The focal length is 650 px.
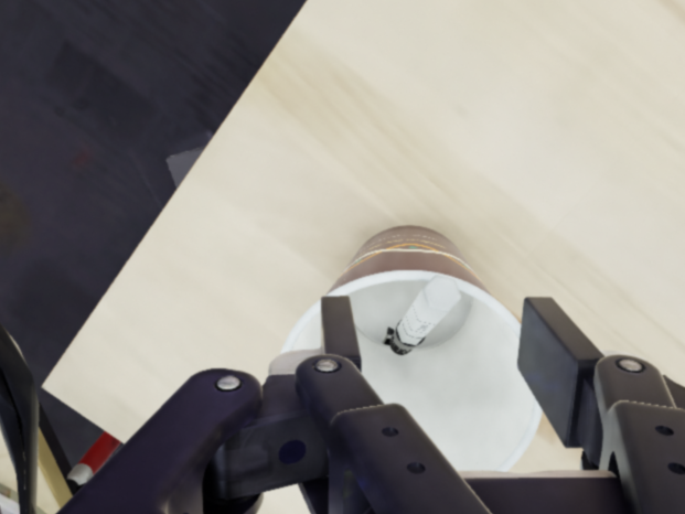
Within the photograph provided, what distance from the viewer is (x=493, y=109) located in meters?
0.287

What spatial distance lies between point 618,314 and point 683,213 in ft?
0.181

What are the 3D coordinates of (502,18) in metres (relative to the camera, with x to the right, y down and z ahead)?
(0.068, -0.101, 0.275)

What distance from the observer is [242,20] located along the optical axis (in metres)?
1.123

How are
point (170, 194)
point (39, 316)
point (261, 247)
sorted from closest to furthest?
point (261, 247), point (170, 194), point (39, 316)

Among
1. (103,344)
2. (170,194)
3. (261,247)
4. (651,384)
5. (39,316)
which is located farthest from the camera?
(39,316)

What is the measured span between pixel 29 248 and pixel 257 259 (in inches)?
44.85

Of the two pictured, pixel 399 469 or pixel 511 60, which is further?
pixel 511 60

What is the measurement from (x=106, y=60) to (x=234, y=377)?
3.887 ft

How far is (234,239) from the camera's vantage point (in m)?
0.318

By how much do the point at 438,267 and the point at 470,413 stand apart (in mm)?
69

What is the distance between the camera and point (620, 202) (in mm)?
294

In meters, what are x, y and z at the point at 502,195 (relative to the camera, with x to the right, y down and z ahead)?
(0.074, -0.028, 0.298)

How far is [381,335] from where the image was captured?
0.314 meters

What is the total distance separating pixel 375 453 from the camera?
91 mm

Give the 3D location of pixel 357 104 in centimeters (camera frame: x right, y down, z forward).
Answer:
(0.7, -6.9, 29.2)

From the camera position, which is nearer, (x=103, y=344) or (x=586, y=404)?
(x=586, y=404)

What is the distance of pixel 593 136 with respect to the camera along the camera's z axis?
28.6cm

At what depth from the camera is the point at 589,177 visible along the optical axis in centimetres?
29.2

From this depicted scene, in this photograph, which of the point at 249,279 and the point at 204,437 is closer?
the point at 204,437

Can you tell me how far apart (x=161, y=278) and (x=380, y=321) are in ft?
0.368

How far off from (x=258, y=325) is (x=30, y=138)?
108.1 centimetres

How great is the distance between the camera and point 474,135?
29.1 centimetres
